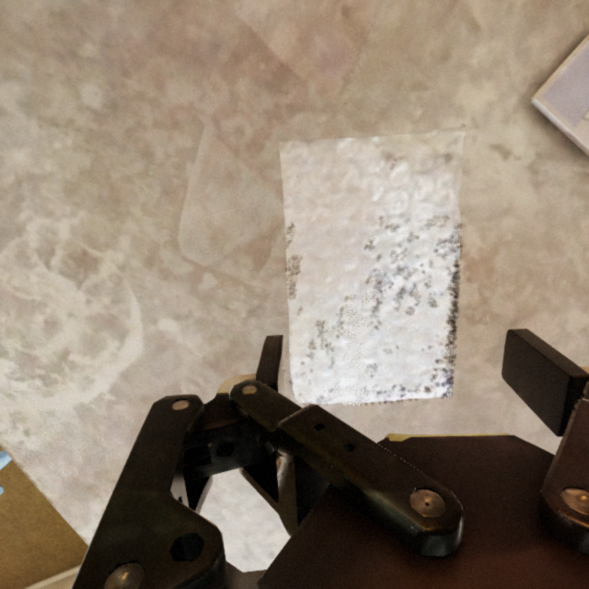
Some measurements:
Between the spot at pixel [527, 19] and the spot at pixel [106, 267], the more distant from the lens is the spot at pixel [106, 267].
The spot at pixel [282, 51] lies at roughly 16.1 cm from the camera.
In camera coordinates, the clear bubble wrap at [403, 304] has a depth of 17.8 cm.
The distance between the lens and the spot at pixel [213, 411] is 11.0 cm.
The distance between the lens and the spot at pixel [106, 75] is 16.6 cm.
The depth of the spot at pixel [103, 416] is 21.6 cm.
Judging by eye, the spot at pixel [319, 433] is 8.5 cm from the camera.
distance from the clear bubble wrap at [403, 304] to the spot at pixel [319, 433] is roughly 10.7 cm
